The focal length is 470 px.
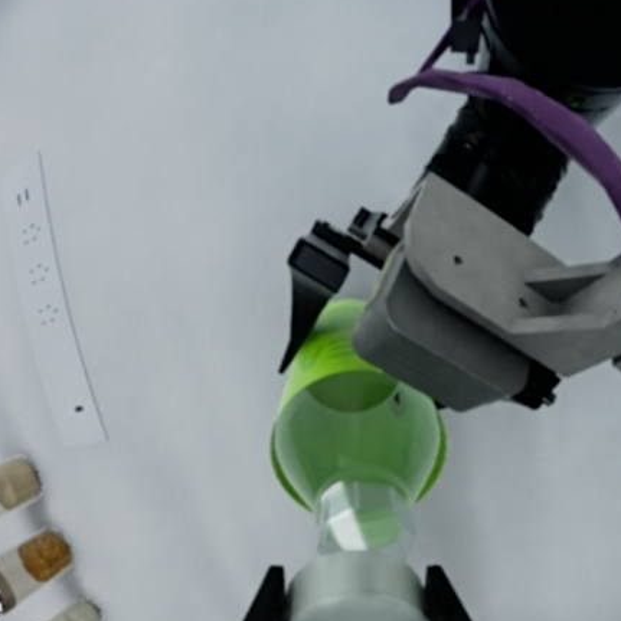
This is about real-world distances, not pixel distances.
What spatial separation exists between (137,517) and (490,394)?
0.413 metres

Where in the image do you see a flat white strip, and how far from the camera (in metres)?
(26, 212), 0.419 metres

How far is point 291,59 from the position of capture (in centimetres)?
33.2

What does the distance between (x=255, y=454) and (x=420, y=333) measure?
29.3 centimetres

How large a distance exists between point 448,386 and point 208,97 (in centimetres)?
33.2

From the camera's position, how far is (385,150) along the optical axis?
318mm

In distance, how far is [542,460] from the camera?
304mm

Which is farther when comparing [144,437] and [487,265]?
[144,437]

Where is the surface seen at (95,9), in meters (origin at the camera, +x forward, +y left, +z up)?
(0.384, 0.231, 0.308)

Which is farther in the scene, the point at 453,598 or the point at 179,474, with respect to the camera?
the point at 179,474

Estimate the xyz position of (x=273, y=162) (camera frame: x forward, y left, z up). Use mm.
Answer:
(342, 29, 112)

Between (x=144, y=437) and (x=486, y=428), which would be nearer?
(x=486, y=428)

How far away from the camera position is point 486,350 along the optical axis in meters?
0.106

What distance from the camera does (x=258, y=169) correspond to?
1.134ft

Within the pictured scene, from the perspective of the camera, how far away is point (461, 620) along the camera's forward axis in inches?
2.82

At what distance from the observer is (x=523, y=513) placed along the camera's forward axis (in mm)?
310

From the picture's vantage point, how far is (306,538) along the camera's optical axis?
360mm

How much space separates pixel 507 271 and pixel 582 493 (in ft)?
0.939
